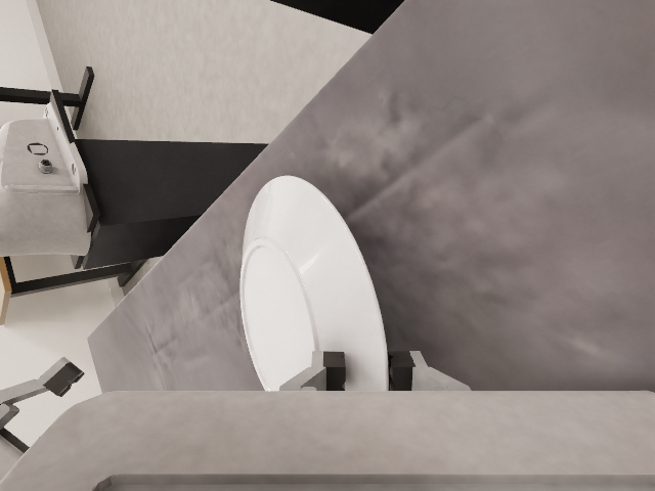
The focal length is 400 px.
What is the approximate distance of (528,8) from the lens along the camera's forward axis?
5.90 inches

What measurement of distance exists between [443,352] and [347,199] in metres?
0.10

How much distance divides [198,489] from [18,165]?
1.868ft

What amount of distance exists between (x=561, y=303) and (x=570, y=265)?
1.6cm

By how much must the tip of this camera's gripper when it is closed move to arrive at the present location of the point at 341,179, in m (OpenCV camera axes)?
(-0.009, -0.093, 0.043)

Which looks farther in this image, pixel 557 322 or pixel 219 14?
pixel 219 14

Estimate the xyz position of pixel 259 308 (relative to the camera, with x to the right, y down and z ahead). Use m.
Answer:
(-0.043, 0.040, 0.254)

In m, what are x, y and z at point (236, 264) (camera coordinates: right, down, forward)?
(-0.073, 0.015, 0.324)

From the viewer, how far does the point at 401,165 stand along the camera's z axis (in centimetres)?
20.0

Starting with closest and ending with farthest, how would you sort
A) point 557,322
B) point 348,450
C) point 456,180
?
point 348,450, point 557,322, point 456,180

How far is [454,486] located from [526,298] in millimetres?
94

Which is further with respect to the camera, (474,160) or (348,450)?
(474,160)

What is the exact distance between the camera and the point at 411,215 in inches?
7.88

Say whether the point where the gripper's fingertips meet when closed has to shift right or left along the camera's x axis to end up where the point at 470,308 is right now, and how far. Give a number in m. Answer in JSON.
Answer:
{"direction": "right", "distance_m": 0.049}

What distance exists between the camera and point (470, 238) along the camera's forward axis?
18.0 cm

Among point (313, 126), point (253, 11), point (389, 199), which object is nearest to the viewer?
point (389, 199)

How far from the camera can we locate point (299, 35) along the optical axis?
1.30 m

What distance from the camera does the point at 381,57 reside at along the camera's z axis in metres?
0.20

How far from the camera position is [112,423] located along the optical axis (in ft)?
0.38

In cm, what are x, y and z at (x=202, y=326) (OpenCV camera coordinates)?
(-12.1, 7.8, 38.6)

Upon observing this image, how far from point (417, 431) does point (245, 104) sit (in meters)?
1.60

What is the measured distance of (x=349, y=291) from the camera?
0.18 m

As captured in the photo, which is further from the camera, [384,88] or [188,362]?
[188,362]

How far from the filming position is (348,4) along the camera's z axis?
36.4 centimetres

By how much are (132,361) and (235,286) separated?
1.066 ft

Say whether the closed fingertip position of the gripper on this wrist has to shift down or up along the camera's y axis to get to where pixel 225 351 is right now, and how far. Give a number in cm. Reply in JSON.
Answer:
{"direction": "down", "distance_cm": 4.0}

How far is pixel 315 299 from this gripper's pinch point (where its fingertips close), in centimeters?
3.8
